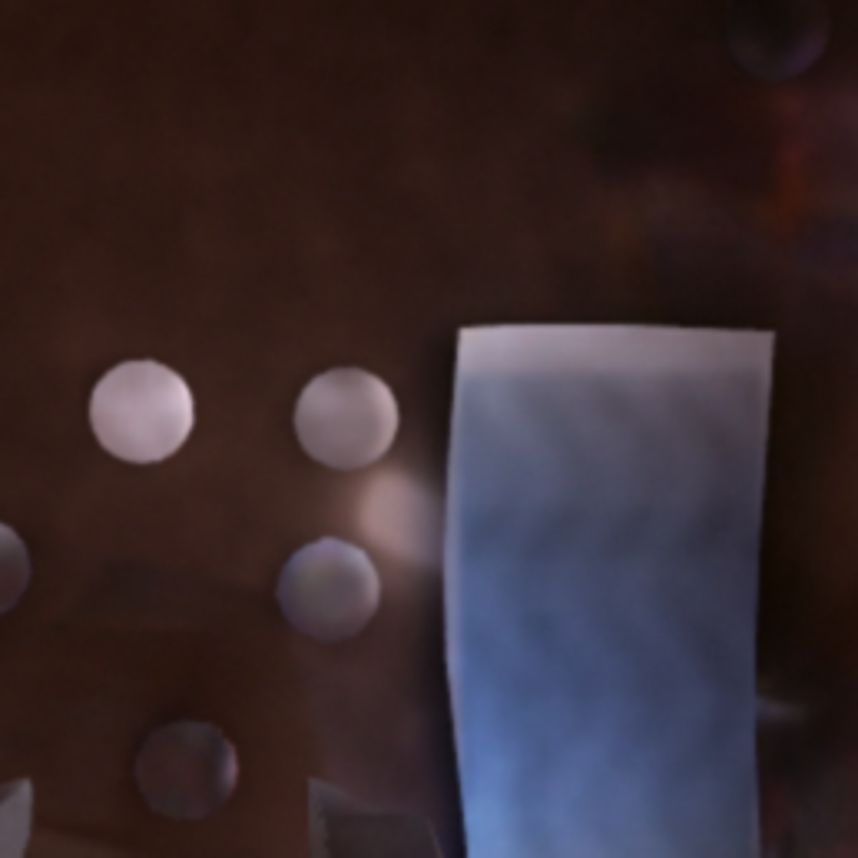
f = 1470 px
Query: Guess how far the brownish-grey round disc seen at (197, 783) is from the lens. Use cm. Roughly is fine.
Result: 36 cm
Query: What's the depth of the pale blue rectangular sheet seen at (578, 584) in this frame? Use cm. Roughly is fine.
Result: 34 cm
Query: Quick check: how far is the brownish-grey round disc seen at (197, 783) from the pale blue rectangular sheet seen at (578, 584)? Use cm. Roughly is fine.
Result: 10 cm
